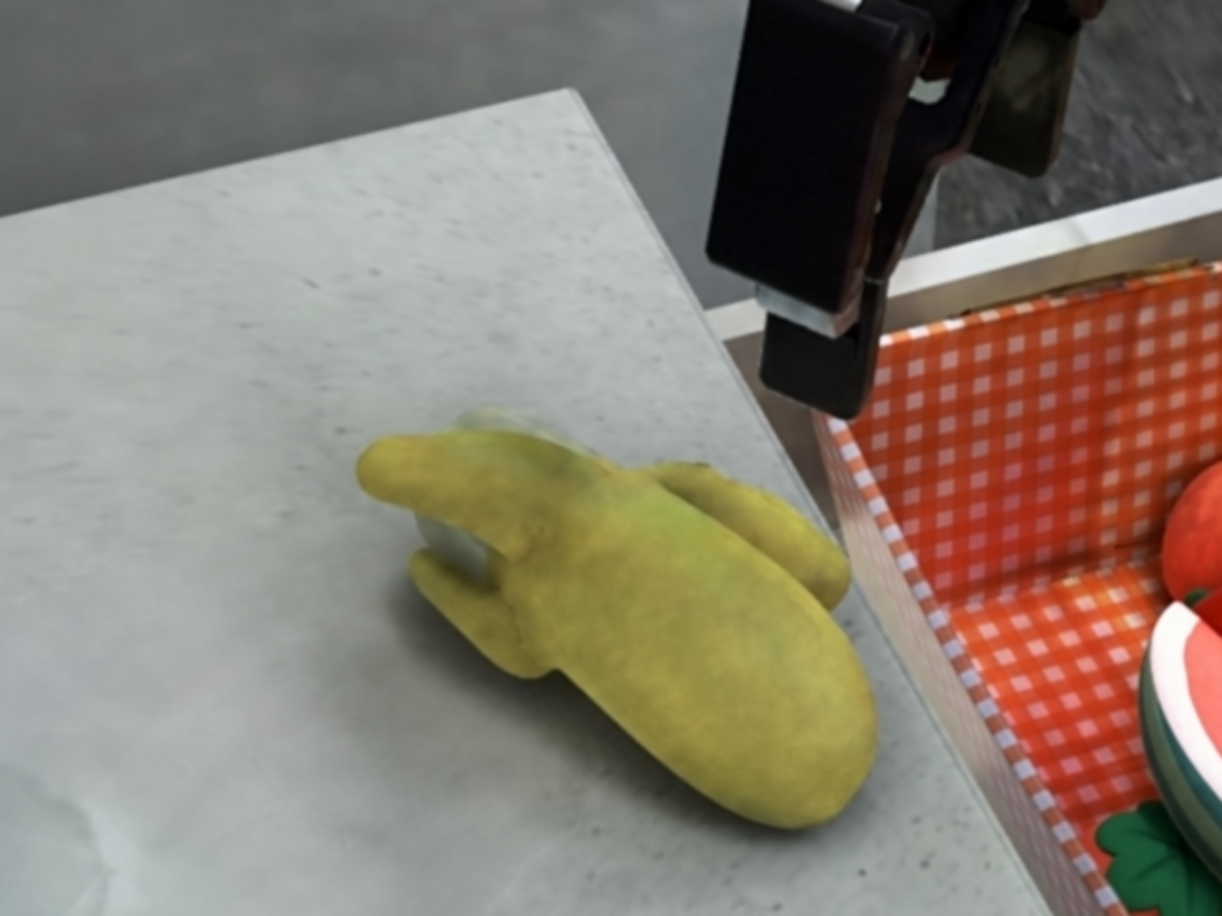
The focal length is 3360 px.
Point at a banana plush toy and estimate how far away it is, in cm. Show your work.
Position in the image: (546, 582)
Edges: (403, 435), (877, 730)
Apparent size = √((877 − 403)² + (730 − 435)²) = 558 px
Real size ≈ 12.3 cm
Depth = focal length × real size / apparent size = 3360 × 12.3 / 558 = 74.1 cm
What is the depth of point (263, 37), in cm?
98.0
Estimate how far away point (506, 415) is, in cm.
77.1
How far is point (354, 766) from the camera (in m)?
0.753
